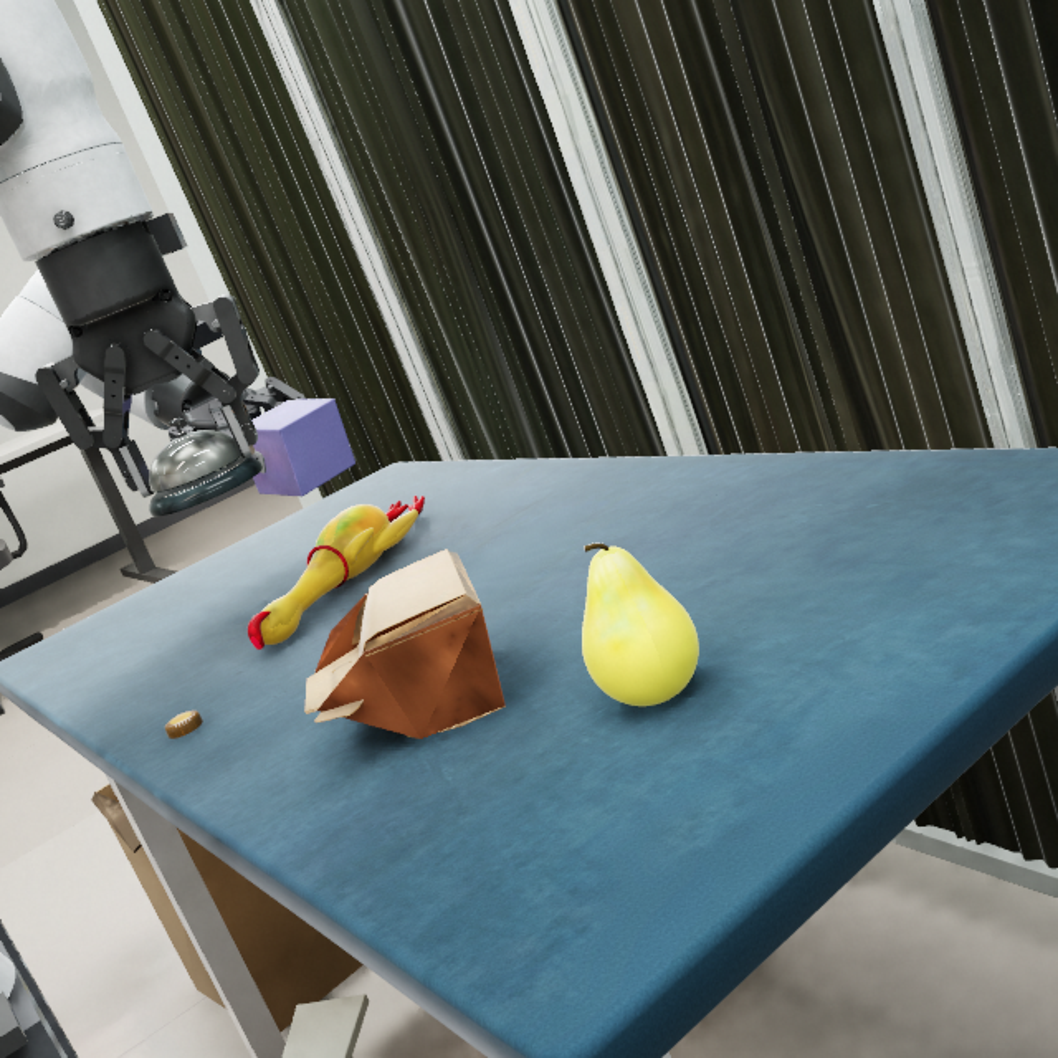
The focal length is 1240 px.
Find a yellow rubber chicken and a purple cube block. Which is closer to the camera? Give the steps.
Yellow rubber chicken: at (369, 534), depth ~ 127.2 cm
Purple cube block: at (288, 445), depth ~ 114.3 cm
Compare the depths: 114.3 < 127.2
Closer: purple cube block
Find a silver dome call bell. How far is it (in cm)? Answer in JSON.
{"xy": [205, 478], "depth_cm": 82.6}
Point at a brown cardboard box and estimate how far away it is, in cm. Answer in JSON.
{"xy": [404, 633], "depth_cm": 80.9}
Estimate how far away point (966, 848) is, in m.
1.474
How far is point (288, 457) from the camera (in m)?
1.145
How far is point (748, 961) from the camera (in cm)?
54.7
